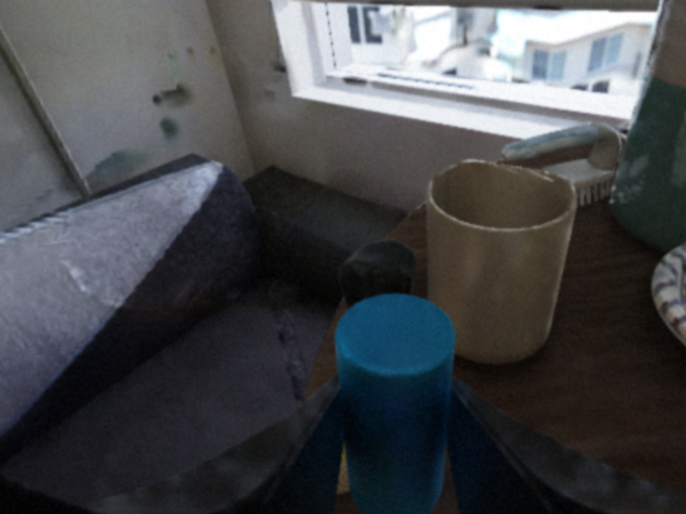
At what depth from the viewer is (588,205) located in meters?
0.375

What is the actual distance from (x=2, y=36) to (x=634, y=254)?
1387 mm

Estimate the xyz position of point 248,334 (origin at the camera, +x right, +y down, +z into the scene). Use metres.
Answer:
(-0.246, 0.205, 1.219)

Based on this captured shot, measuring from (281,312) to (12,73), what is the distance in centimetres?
89.1

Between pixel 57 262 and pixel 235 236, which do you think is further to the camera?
pixel 235 236

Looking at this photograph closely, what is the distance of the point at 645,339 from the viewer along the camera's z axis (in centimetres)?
25.9

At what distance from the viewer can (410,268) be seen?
26.9 centimetres

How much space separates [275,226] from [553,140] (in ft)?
3.435

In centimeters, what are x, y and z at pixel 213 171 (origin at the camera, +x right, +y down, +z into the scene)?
(-36.5, -24.8, 128.0)

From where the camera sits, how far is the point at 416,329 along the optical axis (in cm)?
10.6

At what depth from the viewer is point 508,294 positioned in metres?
0.220

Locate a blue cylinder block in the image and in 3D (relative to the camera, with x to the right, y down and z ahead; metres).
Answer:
[382, 357], at (0.009, 0.022, 0.099)

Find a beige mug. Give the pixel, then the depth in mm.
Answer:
[487,294], 224 mm

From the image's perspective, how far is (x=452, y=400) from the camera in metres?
0.108

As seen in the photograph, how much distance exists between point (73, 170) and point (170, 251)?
1.325ft

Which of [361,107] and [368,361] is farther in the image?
[361,107]

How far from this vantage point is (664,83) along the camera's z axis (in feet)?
0.870

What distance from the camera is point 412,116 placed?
111.8 cm

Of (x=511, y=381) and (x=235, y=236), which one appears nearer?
(x=511, y=381)
